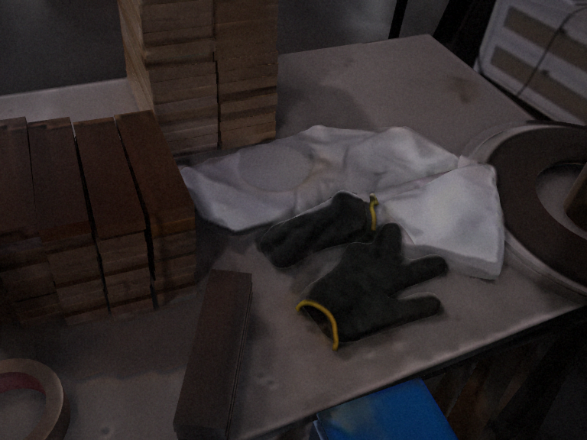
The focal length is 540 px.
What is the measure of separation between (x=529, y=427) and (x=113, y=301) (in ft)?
3.376

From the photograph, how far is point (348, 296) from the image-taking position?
0.649m

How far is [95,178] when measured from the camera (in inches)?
21.81

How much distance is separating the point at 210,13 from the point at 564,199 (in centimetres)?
58.4

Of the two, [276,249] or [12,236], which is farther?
[276,249]

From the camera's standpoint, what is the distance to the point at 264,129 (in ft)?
2.807

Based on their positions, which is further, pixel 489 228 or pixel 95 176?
pixel 489 228

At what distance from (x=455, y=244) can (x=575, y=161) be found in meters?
0.302

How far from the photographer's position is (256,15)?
0.717 meters

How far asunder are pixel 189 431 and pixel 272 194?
0.380 meters

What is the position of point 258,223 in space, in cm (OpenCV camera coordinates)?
(-4.7, 0.5, 73.2)

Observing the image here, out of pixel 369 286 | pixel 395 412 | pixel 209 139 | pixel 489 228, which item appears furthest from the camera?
pixel 209 139

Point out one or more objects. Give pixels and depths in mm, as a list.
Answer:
- brown block [206,354]: 514 mm
- tape roll [26,369]: 527 mm
- crumpled grey glove [339,230]: 724 mm
- white cloth [458,212]: 748 mm
- brown board [154,190]: 548 mm
- open grey glove [362,287]: 658 mm

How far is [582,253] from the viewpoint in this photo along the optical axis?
2.340 ft

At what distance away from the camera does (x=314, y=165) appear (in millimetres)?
826

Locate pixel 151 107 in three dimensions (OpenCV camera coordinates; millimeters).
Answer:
(-202, -160, 765)

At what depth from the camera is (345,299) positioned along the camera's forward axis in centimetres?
64.4

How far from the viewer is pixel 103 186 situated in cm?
54.7
